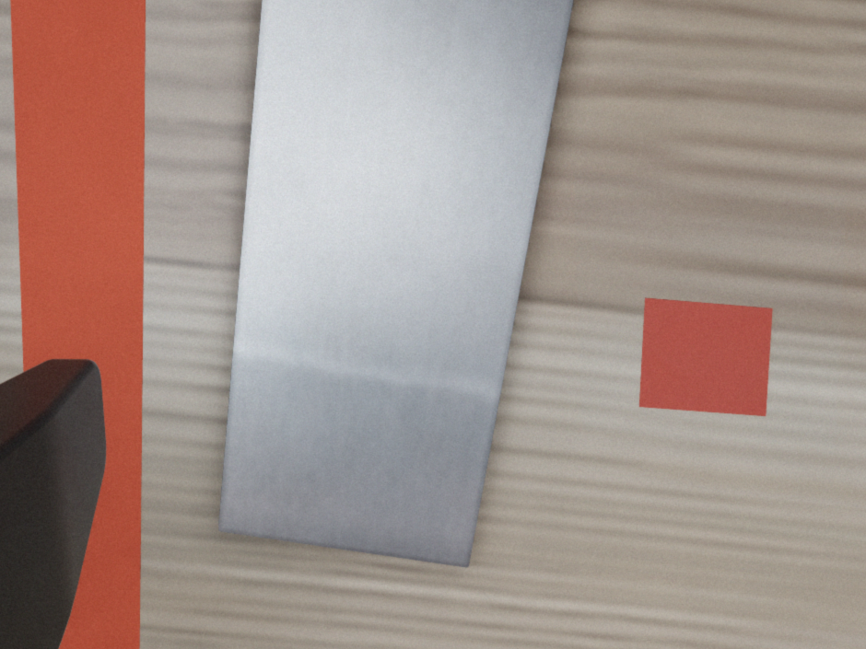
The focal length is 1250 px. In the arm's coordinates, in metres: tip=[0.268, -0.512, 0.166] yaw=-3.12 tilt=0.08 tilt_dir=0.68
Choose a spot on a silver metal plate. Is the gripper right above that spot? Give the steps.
Silver metal plate: at (399, 234)
Spot straight below the gripper: (500, 120)
Gap right in the image ≈ -0.015 m
Gap up in the image ≈ -0.019 m
Image right, in the arm's axes = (cos(yaw), sin(yaw)) = (cos(-3.12), sin(-3.12)) = (-1.000, -0.022)
Image up, in the arm's axes = (-sin(yaw), cos(yaw)) = (0.022, -1.000)
Move = gap right * image right + gap up * image up = -0.015 * (-1.000, -0.022) + (-0.019) * (0.022, -1.000) = (0.015, 0.019) m
New position = tip + move = (0.268, -0.512) + (0.015, 0.019) = (0.283, -0.493) m
Distance to move = sqrt(0.015^2 + 0.019^2) = 0.024 m
Lined up (within 0.02 m)? 0.024 >= 0.02, so no
